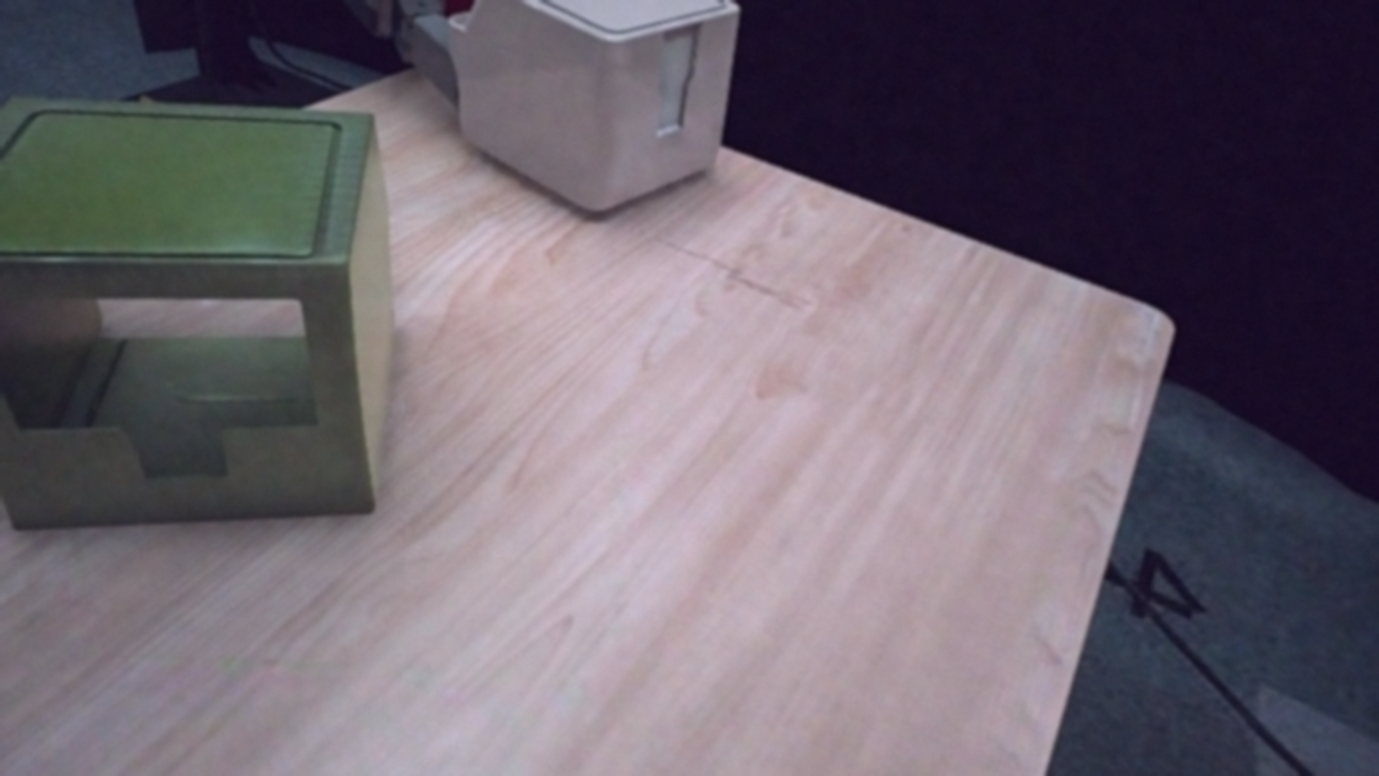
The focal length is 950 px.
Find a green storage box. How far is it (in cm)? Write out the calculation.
Location: (311, 184)
Edge pixels: (197, 104), (197, 522)
Apparent size = 522 - 104 = 418 px
Real size ≈ 17.3 cm
Distance = focal length * real size / apparent size = 950 * 17.3 / 418 = 39.3 cm
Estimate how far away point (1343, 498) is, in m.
1.481
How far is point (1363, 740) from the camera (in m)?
1.131
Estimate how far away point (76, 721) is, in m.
0.319
